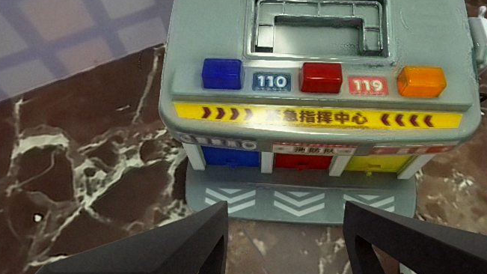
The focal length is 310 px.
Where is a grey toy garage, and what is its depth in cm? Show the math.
Position in the image: (340, 58)
Endpoints: (160, 81), (479, 89)
Span in the image = sqrt((479 - 160)**2 + (89 - 81)**2) = 319 px
True span ~ 23.2 cm
Depth = focal length * true span / span in the image = 310 * 23.2 / 319 = 22.5 cm
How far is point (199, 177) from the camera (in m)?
0.32
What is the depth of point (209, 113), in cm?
22.2
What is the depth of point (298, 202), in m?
0.31
